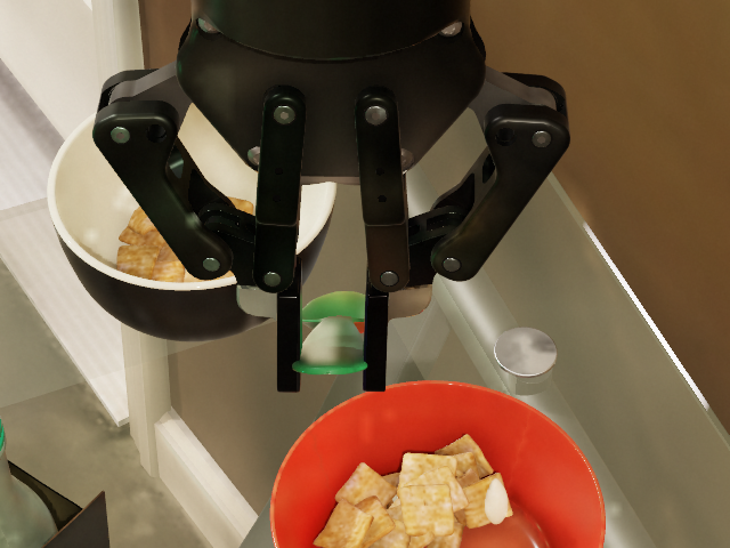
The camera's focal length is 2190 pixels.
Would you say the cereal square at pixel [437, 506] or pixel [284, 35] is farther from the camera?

the cereal square at pixel [437, 506]

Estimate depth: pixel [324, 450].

817 mm

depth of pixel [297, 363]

650 mm

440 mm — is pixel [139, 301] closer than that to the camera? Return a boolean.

false

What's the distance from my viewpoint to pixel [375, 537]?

810 mm

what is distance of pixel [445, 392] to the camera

824 mm

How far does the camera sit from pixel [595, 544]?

779 mm

